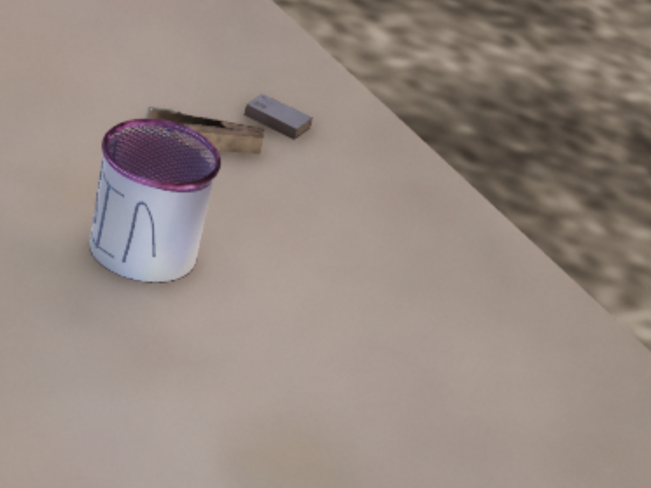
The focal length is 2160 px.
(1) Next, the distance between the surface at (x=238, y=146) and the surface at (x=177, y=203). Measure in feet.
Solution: Approx. 0.8 ft.
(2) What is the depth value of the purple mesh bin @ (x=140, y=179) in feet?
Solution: Approx. 5.2 ft.
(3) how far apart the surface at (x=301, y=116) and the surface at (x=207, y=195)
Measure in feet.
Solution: Approx. 0.9 ft.
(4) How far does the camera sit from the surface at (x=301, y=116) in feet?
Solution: Approx. 6.2 ft.
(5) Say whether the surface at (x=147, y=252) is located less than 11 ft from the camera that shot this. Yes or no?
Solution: Yes.
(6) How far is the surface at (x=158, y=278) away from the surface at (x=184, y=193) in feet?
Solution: Approx. 0.3 ft.
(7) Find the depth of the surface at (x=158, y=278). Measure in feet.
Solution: Approx. 5.4 ft.
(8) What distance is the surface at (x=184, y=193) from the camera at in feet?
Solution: Approx. 5.2 ft.
